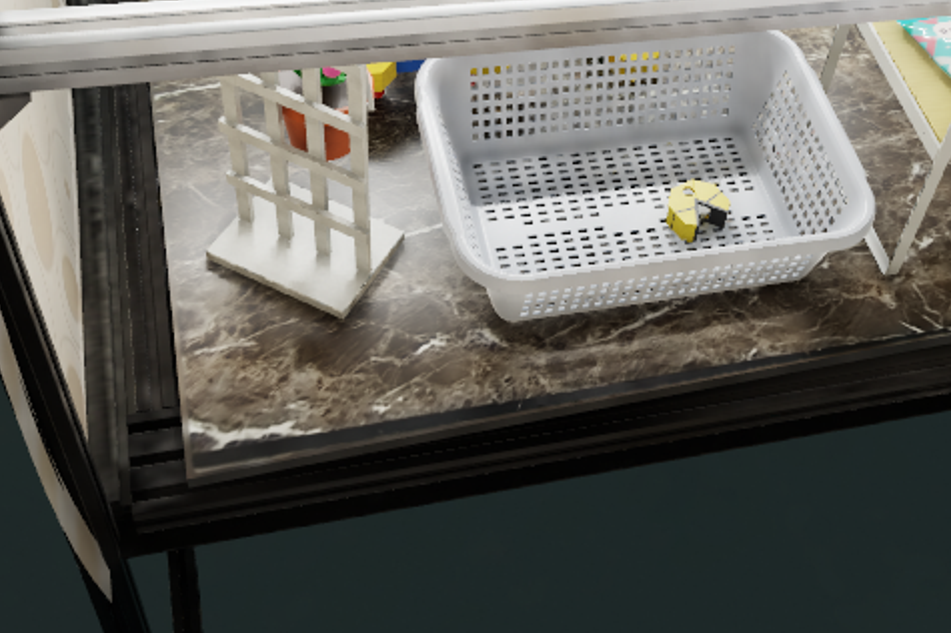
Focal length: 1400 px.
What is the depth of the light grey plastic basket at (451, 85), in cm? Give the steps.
Real span ≈ 35.9 cm
Edges: (434, 195), (846, 136)
Span in pixels = √((846 - 434)² + (195 - 136)²) = 416 px
Distance = focal length × real span / span in pixels = 1400 × 35.9 / 416 = 120.8 cm
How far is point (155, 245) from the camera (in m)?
1.194
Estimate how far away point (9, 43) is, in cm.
68.7
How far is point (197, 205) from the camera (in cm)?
119.4
